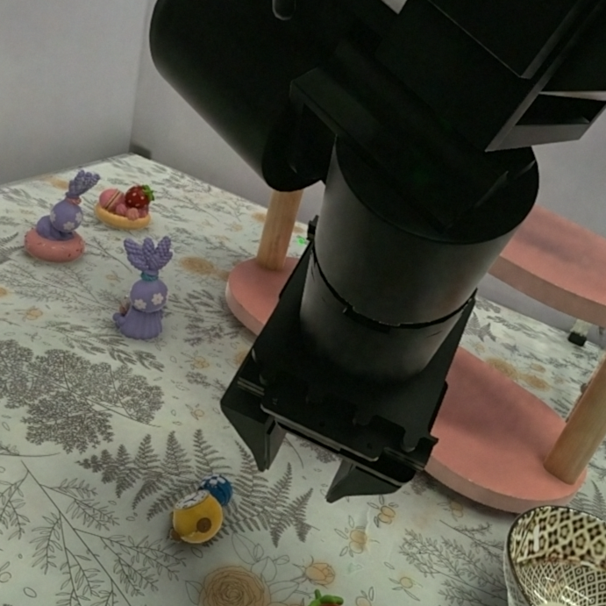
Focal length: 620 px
Edge to edge, the yellow toy figurine near column 195, row 517 spans 3.0 cm.
The distance separating the yellow toy figurine near column 195, row 517 and the purple toy figurine near column 136, row 321 is roughly 22.4 cm.
The direct distance between the plastic toy near column 51, row 232 and the toy strawberry pastry near column 130, row 210 works out to 11.4 cm.
End to end, the yellow toy figurine near column 195, row 517 spans about 4.7 cm.
